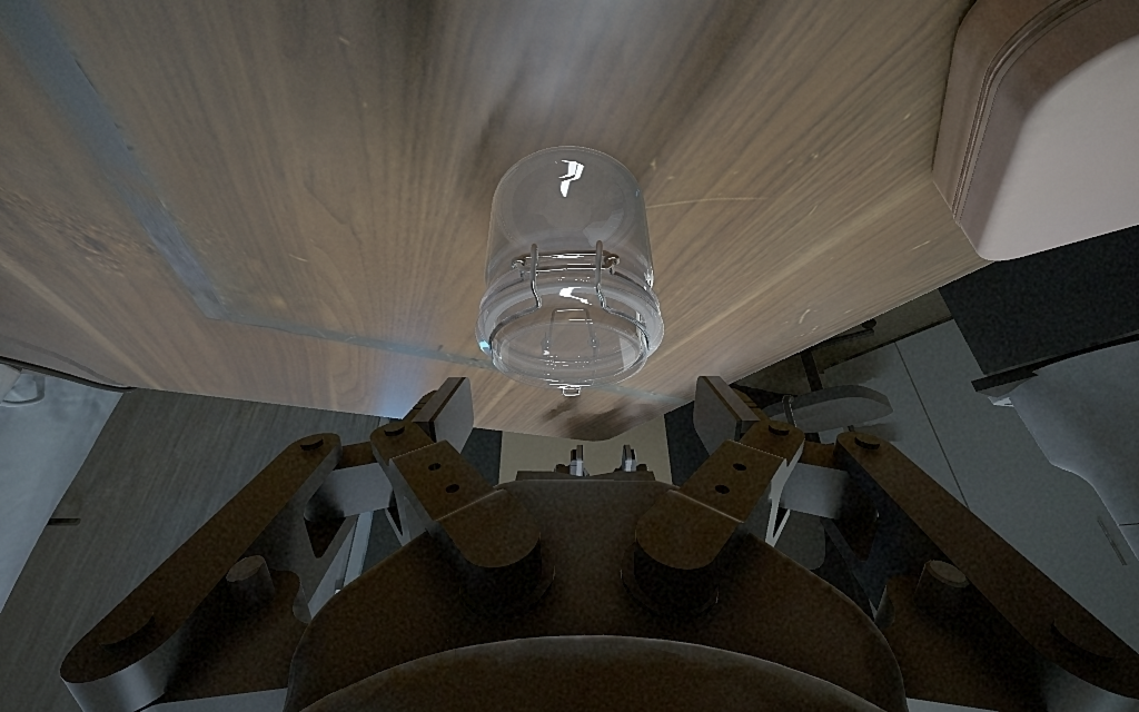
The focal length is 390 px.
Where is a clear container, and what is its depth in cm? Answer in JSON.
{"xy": [580, 273], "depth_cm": 13.6}
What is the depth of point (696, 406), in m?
0.144
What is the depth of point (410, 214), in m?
0.208
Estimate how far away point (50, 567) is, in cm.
109.1
